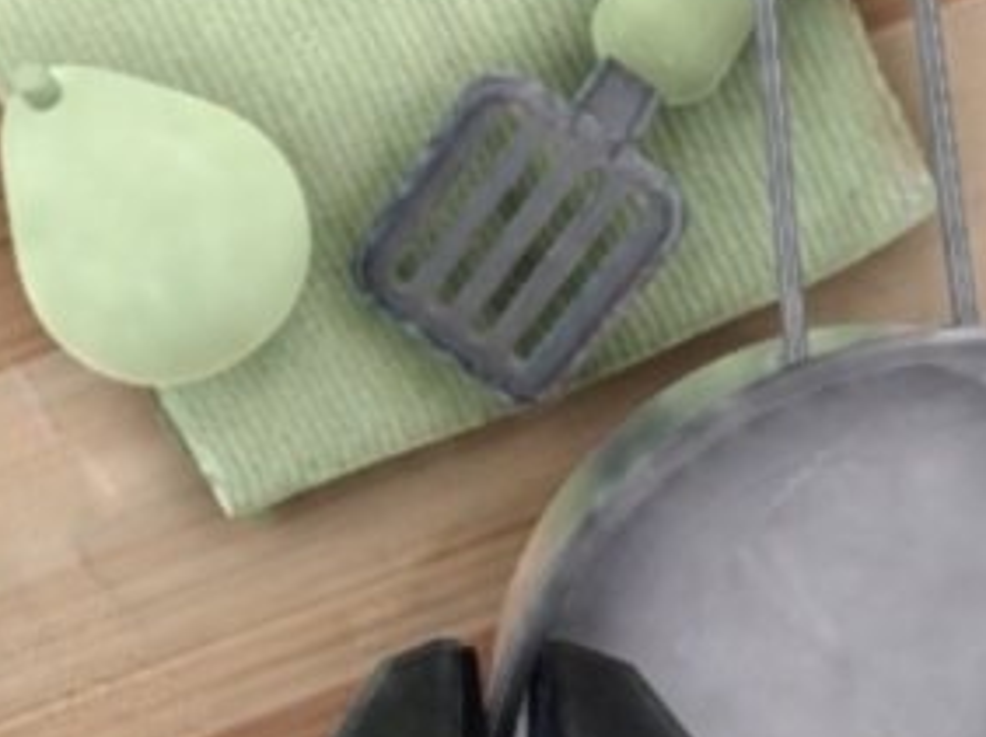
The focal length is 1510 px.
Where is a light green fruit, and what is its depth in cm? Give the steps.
Pixel: (96, 158)
Endpoints: (155, 84), (155, 384)
Apparent size = 384 − 84 = 300 px
Physical size ≈ 3.5 cm
Distance = focal length × physical size / apparent size = 1510 × 3.5 / 300 = 17.6 cm
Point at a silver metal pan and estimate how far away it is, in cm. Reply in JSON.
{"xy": [910, 689], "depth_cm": 18.8}
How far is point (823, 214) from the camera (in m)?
0.20
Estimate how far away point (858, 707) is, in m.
0.19
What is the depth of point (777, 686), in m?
0.19
